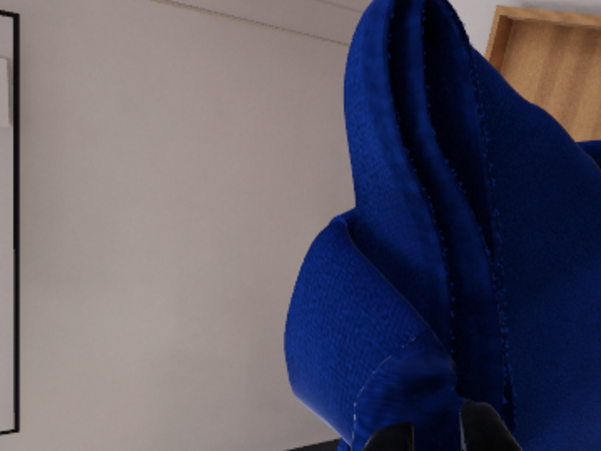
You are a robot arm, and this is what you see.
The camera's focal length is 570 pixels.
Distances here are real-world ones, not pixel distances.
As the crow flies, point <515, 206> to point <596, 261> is 5.0 cm.
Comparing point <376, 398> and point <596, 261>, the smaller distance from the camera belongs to point <376, 398>.
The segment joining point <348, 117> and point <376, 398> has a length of 6.3 cm.
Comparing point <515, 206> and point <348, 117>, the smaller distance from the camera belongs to point <348, 117>.
